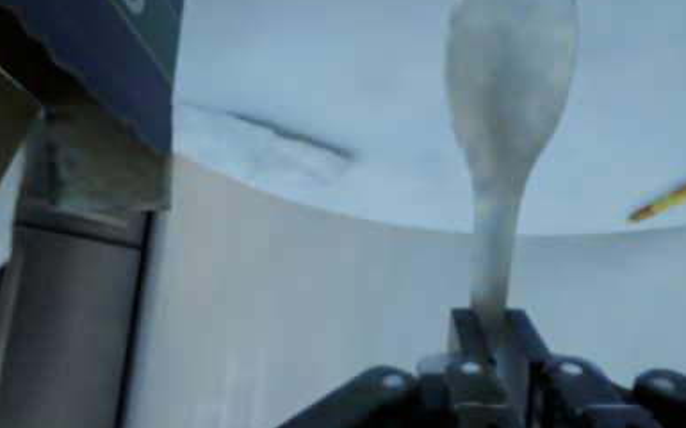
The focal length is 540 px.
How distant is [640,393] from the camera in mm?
110

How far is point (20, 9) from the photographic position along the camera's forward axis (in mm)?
117

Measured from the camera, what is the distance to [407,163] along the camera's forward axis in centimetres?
51.6

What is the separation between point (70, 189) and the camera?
0.19 meters

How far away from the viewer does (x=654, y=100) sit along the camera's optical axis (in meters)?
0.39

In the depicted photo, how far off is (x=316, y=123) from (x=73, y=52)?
1.081 ft

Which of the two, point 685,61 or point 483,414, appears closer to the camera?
point 483,414

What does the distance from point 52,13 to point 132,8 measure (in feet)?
0.13

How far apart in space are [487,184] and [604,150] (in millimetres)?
369

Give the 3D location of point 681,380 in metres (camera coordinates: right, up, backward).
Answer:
(0.075, -0.037, -0.112)

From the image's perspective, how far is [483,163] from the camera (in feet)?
0.48

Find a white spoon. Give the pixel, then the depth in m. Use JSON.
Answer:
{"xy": [514, 122], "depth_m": 0.148}

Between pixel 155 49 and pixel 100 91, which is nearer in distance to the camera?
pixel 100 91

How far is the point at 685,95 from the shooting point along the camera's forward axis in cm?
37.5

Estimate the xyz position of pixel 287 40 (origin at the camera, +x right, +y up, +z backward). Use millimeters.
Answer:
(-33, 109, -359)

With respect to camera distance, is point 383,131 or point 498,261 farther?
point 383,131

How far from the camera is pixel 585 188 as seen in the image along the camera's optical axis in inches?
21.21

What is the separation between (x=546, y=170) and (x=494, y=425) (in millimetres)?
455
